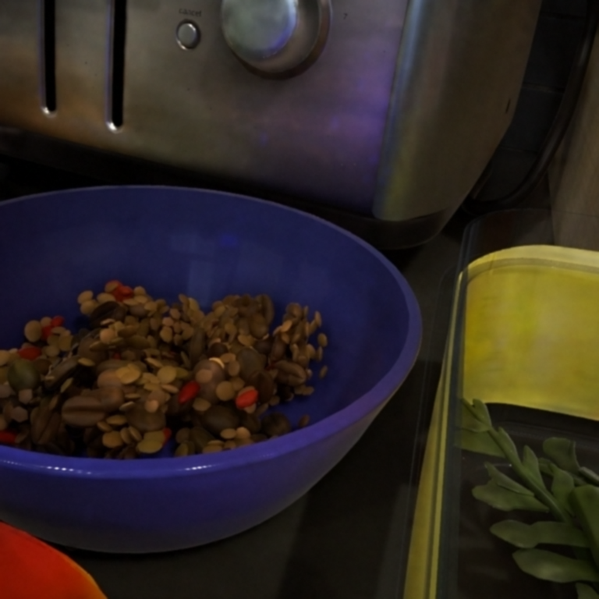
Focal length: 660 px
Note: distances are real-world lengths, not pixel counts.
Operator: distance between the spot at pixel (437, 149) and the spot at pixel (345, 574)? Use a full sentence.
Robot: The distance from the spot at pixel (437, 149) to the spot at pixel (345, 574) is 14.8 centimetres.
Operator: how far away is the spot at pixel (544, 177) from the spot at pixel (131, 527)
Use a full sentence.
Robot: Going straight from the spot at pixel (131, 527) to the spot at pixel (544, 177) covers 40.3 centimetres.
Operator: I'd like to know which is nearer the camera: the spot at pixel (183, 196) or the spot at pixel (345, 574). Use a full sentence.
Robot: Weighing the spot at pixel (183, 196) against the spot at pixel (345, 574) for camera distance, the nearer is the spot at pixel (345, 574).
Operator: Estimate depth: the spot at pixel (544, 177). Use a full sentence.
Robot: The picture puts the spot at pixel (544, 177) at a depth of 45.4 centimetres.
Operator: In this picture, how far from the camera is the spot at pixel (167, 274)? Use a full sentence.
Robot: From the viewpoint of this photo, the spot at pixel (167, 274) is 23.8 centimetres away.
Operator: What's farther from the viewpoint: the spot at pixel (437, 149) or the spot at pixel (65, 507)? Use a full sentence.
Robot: Of the pair the spot at pixel (437, 149) and the spot at pixel (65, 507), the one farther out is the spot at pixel (437, 149).
